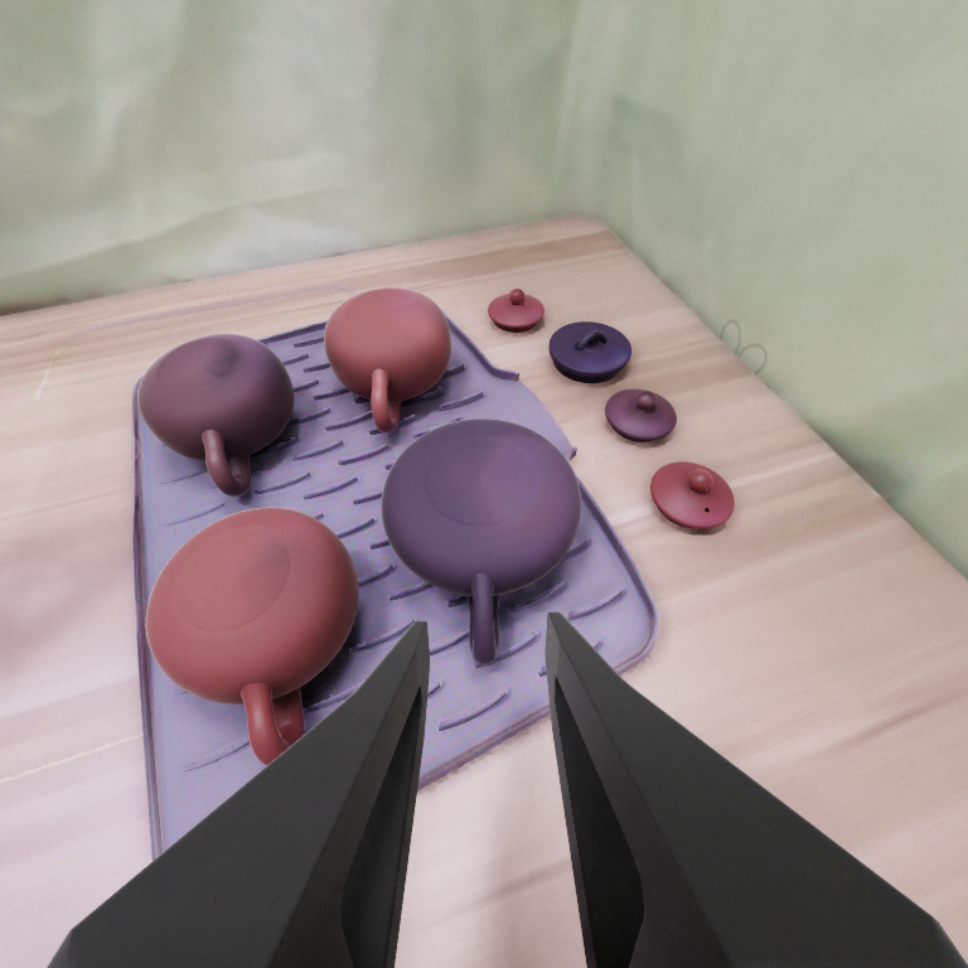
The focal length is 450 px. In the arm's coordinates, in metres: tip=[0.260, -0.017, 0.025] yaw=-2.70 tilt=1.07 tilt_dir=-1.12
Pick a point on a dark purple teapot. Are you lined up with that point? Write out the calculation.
Dark purple teapot: pixel (485, 492)
Spot straight below the gripper: (488, 712)
Error right in the picture ≈ -0.001 m
Error up in the picture ≈ 0.081 m
Picture right, in the arm's axes = (cos(yaw), sin(yaw)) = (cos(-2.70), sin(-2.70)) = (-0.904, -0.427)
Picture up, in the arm's axes = (-sin(yaw), cos(yaw)) = (0.427, -0.904)
Move = error right × picture right + error up × picture up = -0.001 × (-0.904, -0.427) + 0.081 × (0.427, -0.904) = (0.035, -0.073) m
Target = tip + move = (0.260, -0.017) + (0.035, -0.073) = (0.295, -0.090) m
Length of the move = √(0.035² + (-0.073)²) = 0.081 m
Lined up (within 0.02 m)? 0.081 ≥ 0.02, so no
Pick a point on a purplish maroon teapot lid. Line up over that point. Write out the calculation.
Purplish maroon teapot lid: pixel (638, 421)
Spot straight below the gripper: (488, 712)
Error right in the picture ≈ 0.095 m
Error up in the picture ≈ 0.163 m
Picture right, in the arm's axes = (cos(yaw), sin(yaw)) = (cos(-2.70), sin(-2.70)) = (-0.904, -0.427)
Picture up, in the arm's axes = (-sin(yaw), cos(yaw)) = (0.427, -0.904)
Move = error right × picture right + error up × picture up = 0.095 × (-0.904, -0.427) + 0.163 × (0.427, -0.904) = (-0.016, -0.188) m
Target = tip + move = (0.260, -0.017) + (-0.016, -0.188) = (0.244, -0.205) m
Length of the move = √((-0.016)² + (-0.188)²) = 0.189 m
Lined up already (within 0.02 m)? 0.189 ≥ 0.02, so no
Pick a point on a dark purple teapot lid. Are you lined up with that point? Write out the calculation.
Dark purple teapot lid: pixel (586, 361)
Spot straight below the gripper: (488, 712)
Error right in the picture ≈ 0.070 m
Error up in the picture ≈ 0.221 m
Picture right, in the arm's axes = (cos(yaw), sin(yaw)) = (cos(-2.70), sin(-2.70)) = (-0.904, -0.427)
Picture up, in the arm's axes = (-sin(yaw), cos(yaw)) = (0.427, -0.904)
Move = error right × picture right + error up × picture up = 0.070 × (-0.904, -0.427) + 0.221 × (0.427, -0.904) = (0.031, -0.230) m
Target = tip + move = (0.260, -0.017) + (0.031, -0.230) = (0.291, -0.247) m
Length of the move = √(0.031² + (-0.230)²) = 0.232 m
Lined up (within 0.02 m)? 0.232 ≥ 0.02, so no
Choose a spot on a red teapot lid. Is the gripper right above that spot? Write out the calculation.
Red teapot lid: pixel (678, 493)
Spot straight below the gripper: (488, 712)
Error right in the picture ≈ 0.106 m
Error up in the picture ≈ 0.107 m
Picture right, in the arm's axes = (cos(yaw), sin(yaw)) = (cos(-2.70), sin(-2.70)) = (-0.904, -0.427)
Picture up, in the arm's axes = (-sin(yaw), cos(yaw)) = (0.427, -0.904)
Move = error right × picture right + error up × picture up = 0.106 × (-0.904, -0.427) + 0.107 × (0.427, -0.904) = (-0.050, -0.142) m
Target = tip + move = (0.260, -0.017) + (-0.050, -0.142) = (0.210, -0.159) m
Length of the move = √((-0.050)² + (-0.142)²) = 0.151 m
Lined up (within 0.02 m)? 0.151 ≥ 0.02, so no
